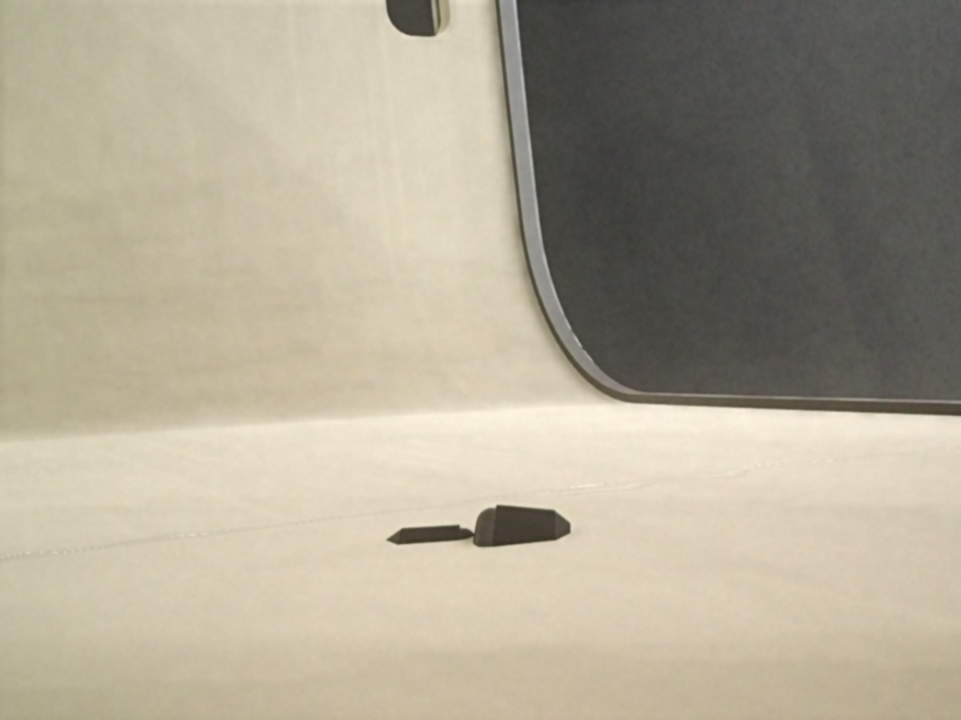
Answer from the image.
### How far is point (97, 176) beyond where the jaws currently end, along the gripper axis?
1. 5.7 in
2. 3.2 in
1. 5.7 in

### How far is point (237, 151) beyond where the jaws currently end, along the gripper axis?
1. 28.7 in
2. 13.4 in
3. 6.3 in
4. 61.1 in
3. 6.3 in

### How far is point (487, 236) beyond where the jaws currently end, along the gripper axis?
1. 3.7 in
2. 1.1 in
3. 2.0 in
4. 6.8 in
4. 6.8 in

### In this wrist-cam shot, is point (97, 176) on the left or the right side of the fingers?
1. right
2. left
2. left

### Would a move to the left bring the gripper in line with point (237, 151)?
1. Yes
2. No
1. Yes

